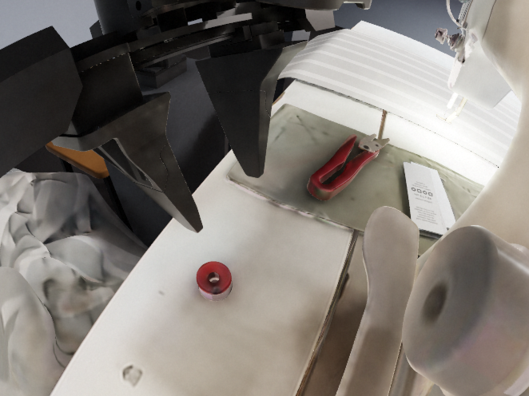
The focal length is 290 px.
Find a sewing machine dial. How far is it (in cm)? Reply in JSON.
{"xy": [472, 318], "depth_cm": 4.0}
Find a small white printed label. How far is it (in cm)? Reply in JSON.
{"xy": [419, 178], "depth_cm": 23.9}
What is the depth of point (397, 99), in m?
0.35
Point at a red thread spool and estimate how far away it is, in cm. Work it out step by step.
Location: (220, 272)
Opposite edges: (197, 284), (231, 278)
Size in pixels = √((231 - 197)² + (284 - 278)²) = 35 px
Real size ≈ 2.0 cm
Distance = focal length · real size / size in pixels = 290 · 2.0 / 35 = 16.6 cm
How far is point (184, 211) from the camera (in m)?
0.12
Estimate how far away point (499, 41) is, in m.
0.13
